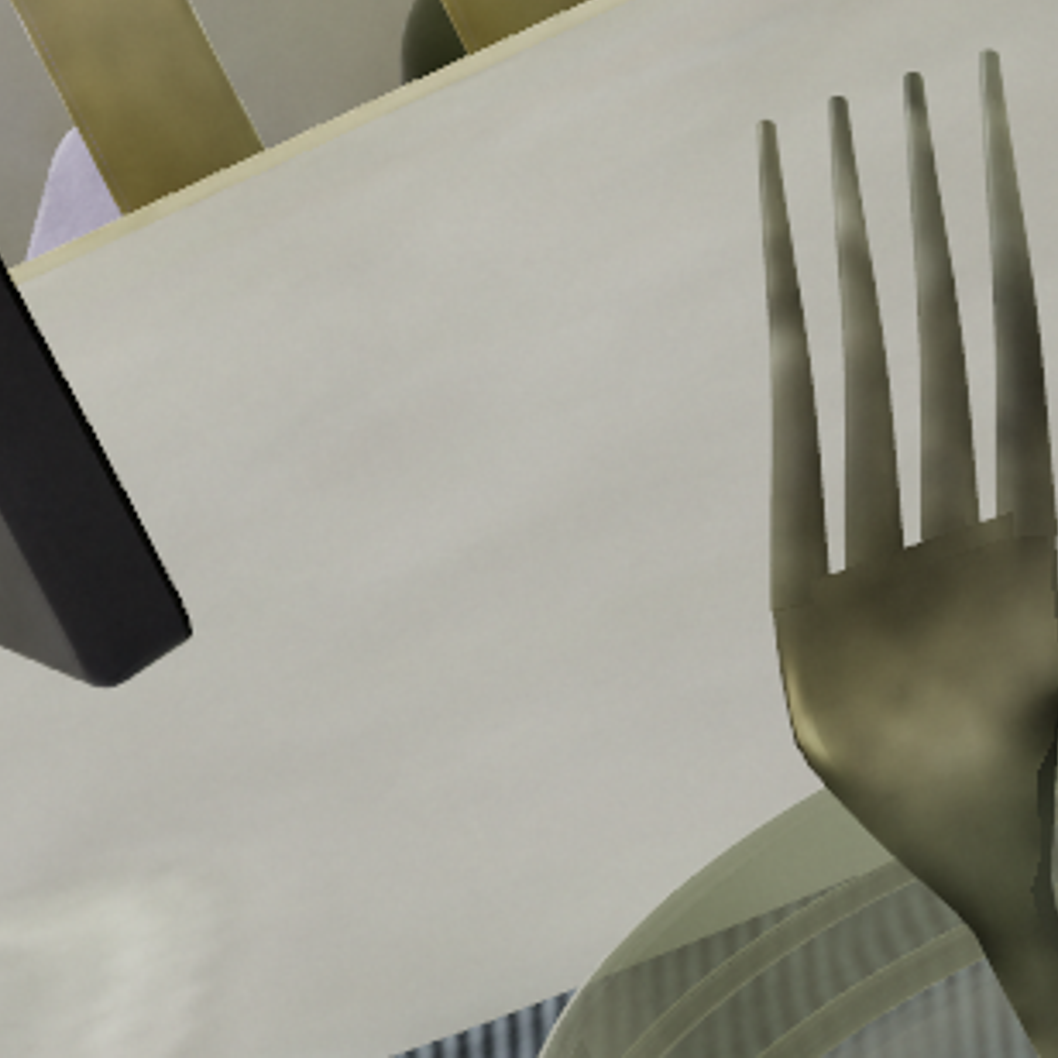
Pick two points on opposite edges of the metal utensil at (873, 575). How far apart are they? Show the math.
Real span ~ 2.1 cm
Edge pixels: (769, 589), (1057, 553)
Apparent span = sqrt((1057 - 769)**2 + (589 - 553)**2) = 290 px
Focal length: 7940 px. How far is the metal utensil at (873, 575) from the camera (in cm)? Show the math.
Depth = focal length * real span / apparent span = 7940 * 2.1 / 290 = 57.5 cm
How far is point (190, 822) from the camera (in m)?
0.96
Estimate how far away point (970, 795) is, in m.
0.56
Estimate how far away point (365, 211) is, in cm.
111.4
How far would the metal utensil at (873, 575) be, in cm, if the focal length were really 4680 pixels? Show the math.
Depth = focal length * real span / apparent span = 4680 * 2.1 / 290 = 33.9 cm
